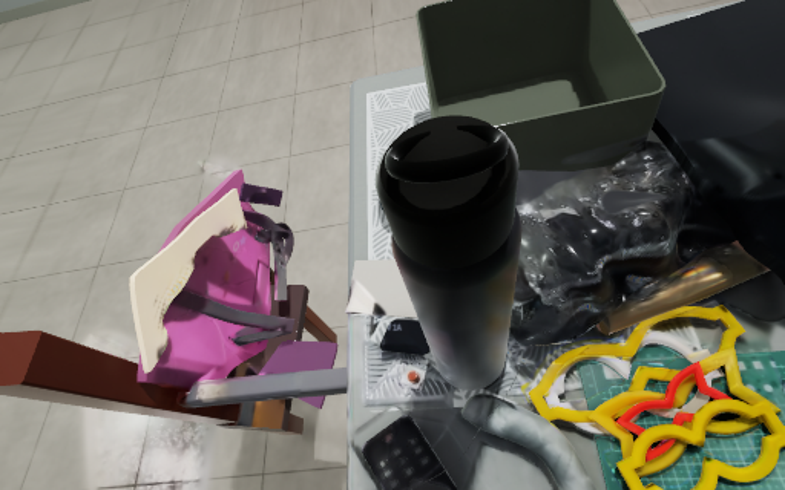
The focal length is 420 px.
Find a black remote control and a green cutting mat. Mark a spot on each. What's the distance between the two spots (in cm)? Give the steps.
Black remote control: at (393, 455), depth ≈ 35.5 cm
Green cutting mat: at (745, 441), depth ≈ 32.5 cm
Gap in the image plane ≈ 27.6 cm
Depth gap = 35.5 - 32.5 = 3.0 cm
Straight-line distance = √(gap in the image plane² + depth gap²) = √(27.6² + 3.0²) = 27.8 cm
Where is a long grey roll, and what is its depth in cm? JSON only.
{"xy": [506, 423], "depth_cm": 34.3}
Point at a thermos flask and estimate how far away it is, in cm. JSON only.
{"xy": [471, 336], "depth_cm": 25.1}
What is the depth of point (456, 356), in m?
0.29
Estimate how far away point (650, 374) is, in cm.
35.5
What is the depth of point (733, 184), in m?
0.33
